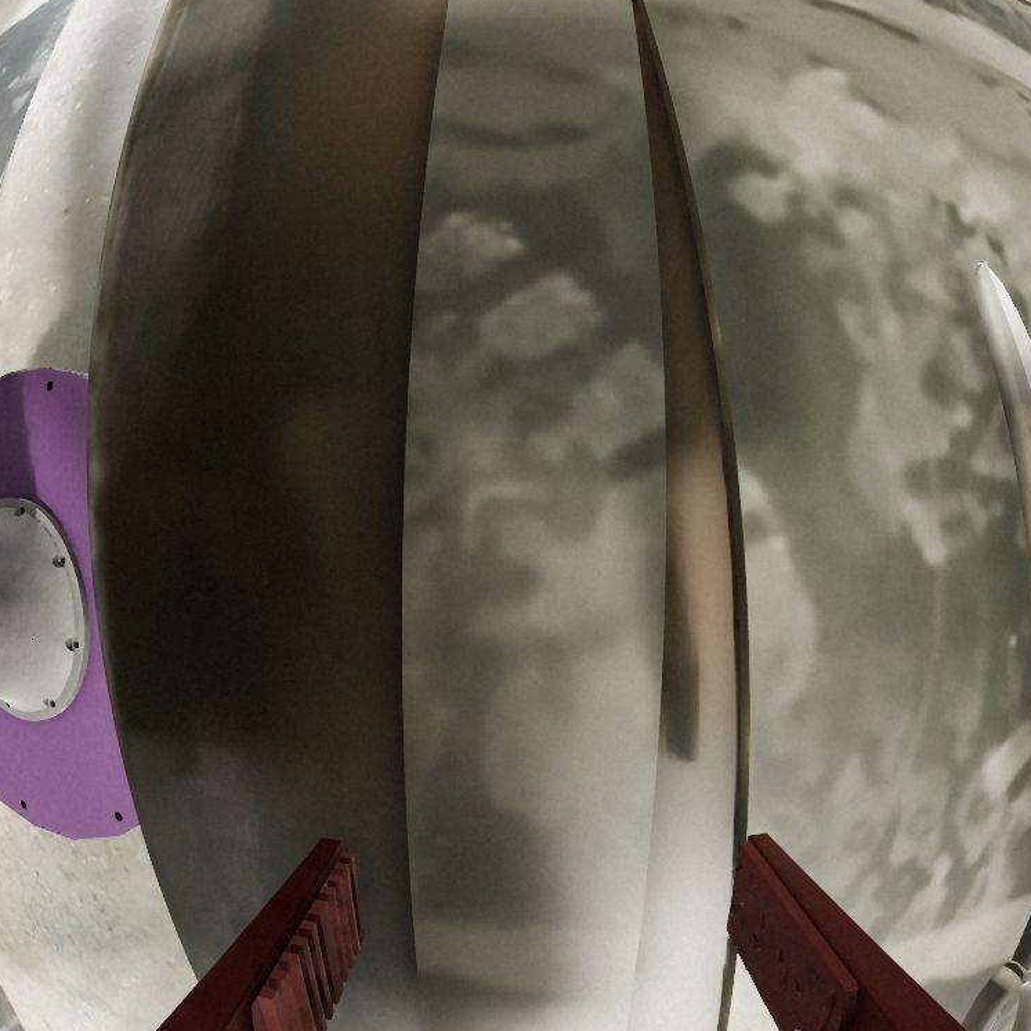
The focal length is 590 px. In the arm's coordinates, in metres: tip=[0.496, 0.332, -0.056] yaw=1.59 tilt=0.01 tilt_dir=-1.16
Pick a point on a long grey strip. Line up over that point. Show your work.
Long grey strip: at (518, 716)
Where the gripper would land: (543, 843)
Error right in the image ≈ -0.004 m
Error up in the image ≈ 0.030 m
Image right, in the arm's axes = (cos(yaw), sin(yaw)) = (cos(1.59), sin(1.59)) = (-0.019, 1.000)
Image up, in the arm's axes = (-sin(yaw), cos(yaw)) = (-1.000, -0.019)
Move = error right * image right + error up * image up = -0.004 * (-0.019, 1.000) + 0.030 * (-1.000, -0.019) = (-0.030, -0.005) m
New position = tip + move = (0.496, 0.332) + (-0.030, -0.005) = (0.466, 0.327) m
Length of the move = sqrt((-0.030)^2 + (-0.005)^2) = 0.030 m
Already lined up (within 0.02 m)? 0.030 >= 0.02, so no
